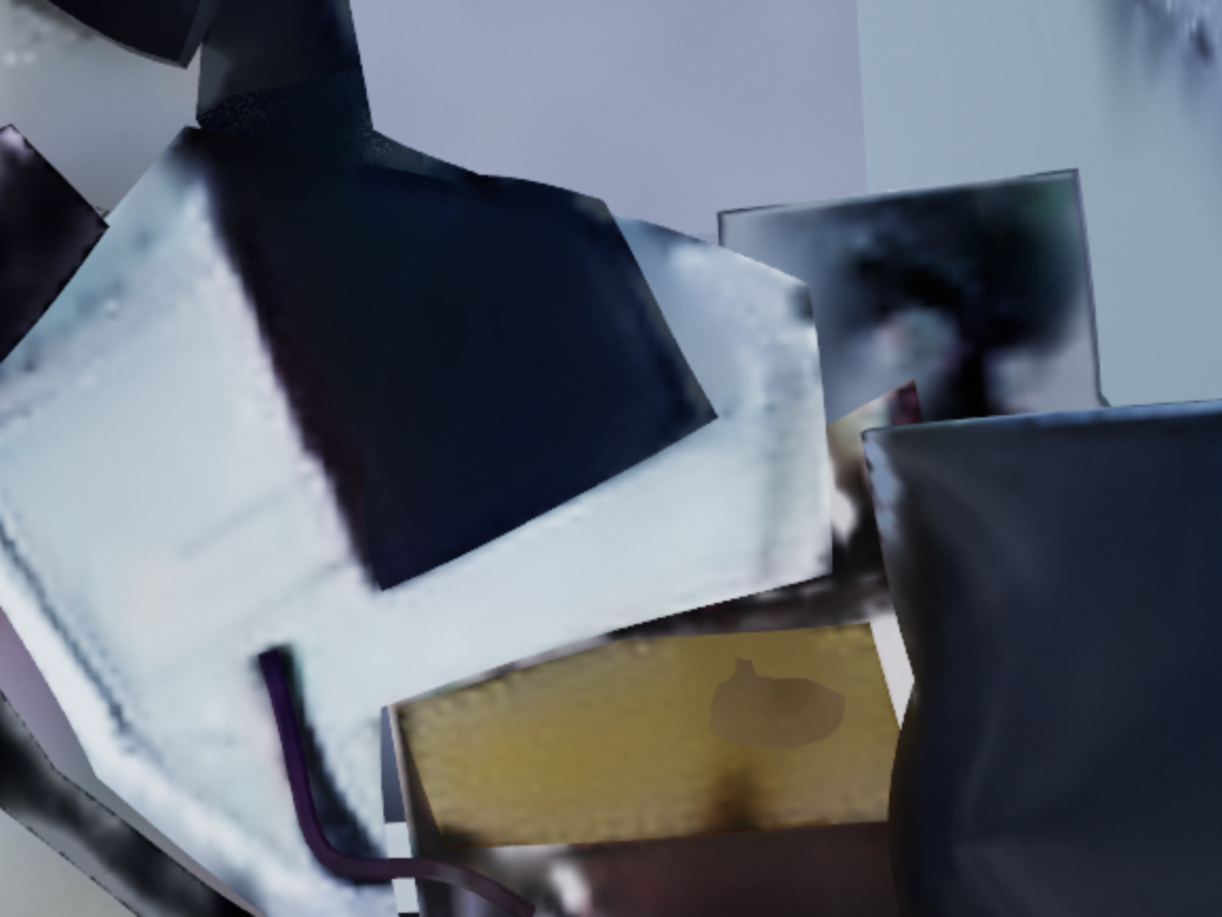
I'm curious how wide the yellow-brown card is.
1.9 inches

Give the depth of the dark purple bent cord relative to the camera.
26.3 inches

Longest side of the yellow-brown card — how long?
4.6 inches

